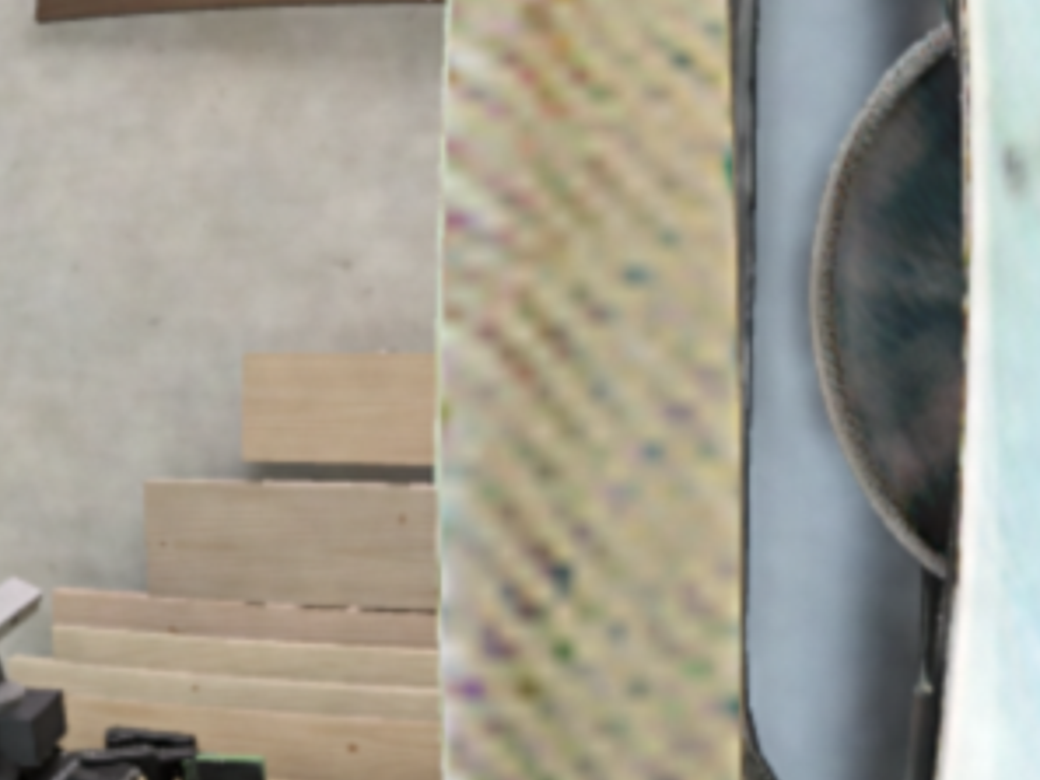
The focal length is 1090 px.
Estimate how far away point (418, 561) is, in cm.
192.6
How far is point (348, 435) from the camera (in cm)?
191.7
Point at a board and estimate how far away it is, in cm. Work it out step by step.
Location: (376, 396)
Edges: (339, 354), (339, 460)
Span in pixels = 460 − 354 = 106 px
Real span ≈ 19.3 cm
Depth = focal length × real span ÷ span in pixels = 1090 × 19.3 ÷ 106 = 198.5 cm
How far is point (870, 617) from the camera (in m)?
0.39
